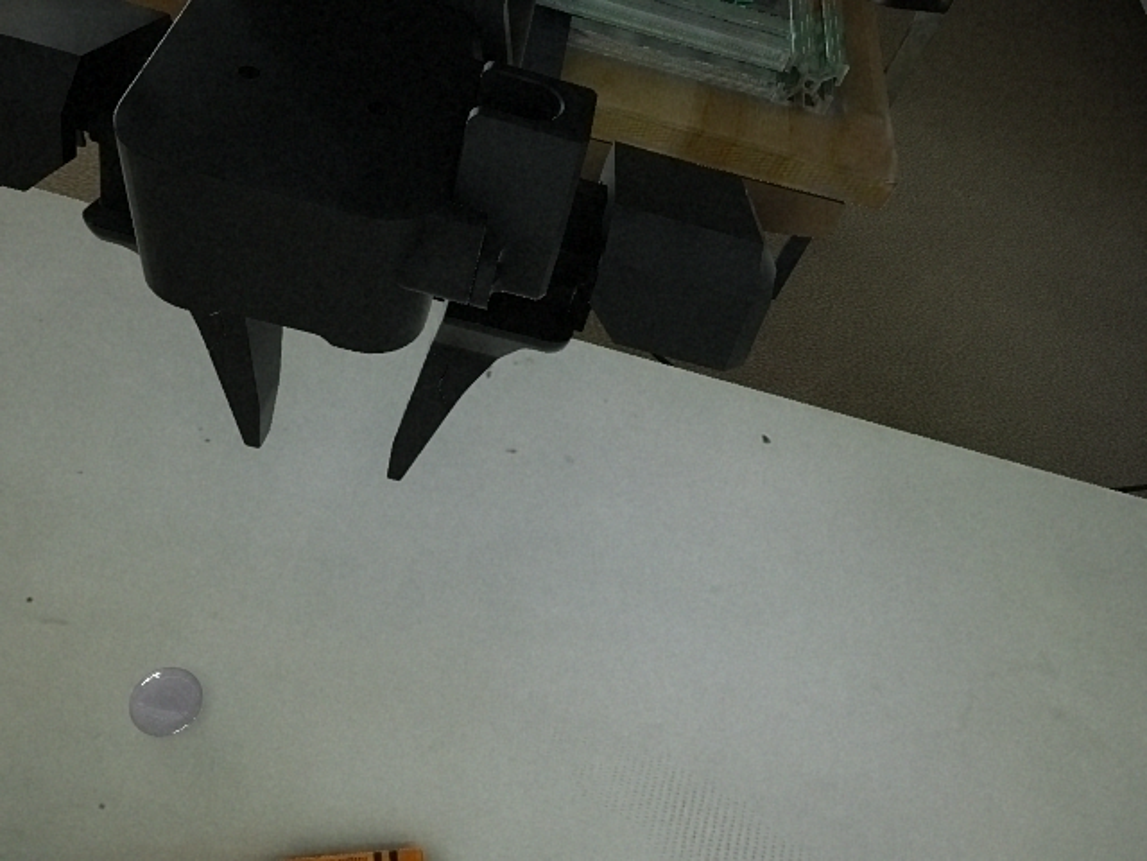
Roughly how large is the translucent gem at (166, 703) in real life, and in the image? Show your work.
Real size ≈ 1.9 cm
Edges: (166, 667), (166, 737)
Apparent size = 737 − 667 = 70 px
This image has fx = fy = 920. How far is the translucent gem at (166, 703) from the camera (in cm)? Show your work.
Distance = focal length × real size / apparent size = 920 × 1.9 / 70 = 25.0 cm
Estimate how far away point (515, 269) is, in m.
0.148
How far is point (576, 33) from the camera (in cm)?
58.8
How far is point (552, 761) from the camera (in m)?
0.278
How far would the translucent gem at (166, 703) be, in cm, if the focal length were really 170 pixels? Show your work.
Distance = focal length × real size / apparent size = 170 × 1.9 / 70 = 4.6 cm
